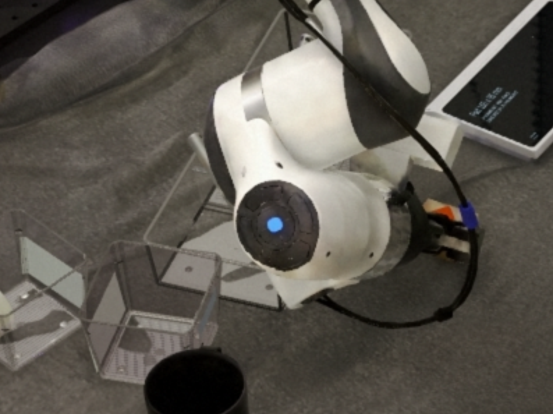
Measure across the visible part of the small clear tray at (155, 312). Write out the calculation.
Real size ~ 11.9 cm
Edge pixels: (138, 384), (158, 245)
Apparent size = sqrt((158 - 138)**2 + (384 - 245)**2) = 140 px
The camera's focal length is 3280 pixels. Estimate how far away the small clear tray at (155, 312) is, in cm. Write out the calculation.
Distance = focal length * real size / apparent size = 3280 * 11.9 / 140 = 278.8 cm
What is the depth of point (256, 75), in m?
2.591
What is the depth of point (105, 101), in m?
3.037
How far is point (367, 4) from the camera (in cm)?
256.9
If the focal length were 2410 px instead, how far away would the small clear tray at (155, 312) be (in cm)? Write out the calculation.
Distance = focal length * real size / apparent size = 2410 * 11.9 / 140 = 204.8 cm
